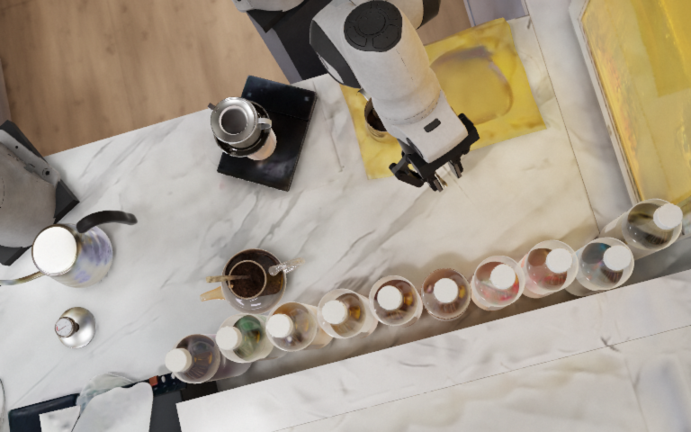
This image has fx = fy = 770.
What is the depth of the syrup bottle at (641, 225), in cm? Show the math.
Real span ≈ 6.7 cm
Opposite edges: (630, 208), (658, 251)
Span in the image = √((658 - 630)² + (251 - 208)²) = 51 px
Distance from the camera = focal length × real span / span in the image = 770 × 6.7 / 51 = 101.2 cm
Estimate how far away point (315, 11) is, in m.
1.44
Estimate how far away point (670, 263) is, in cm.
123.6
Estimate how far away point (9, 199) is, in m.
1.24
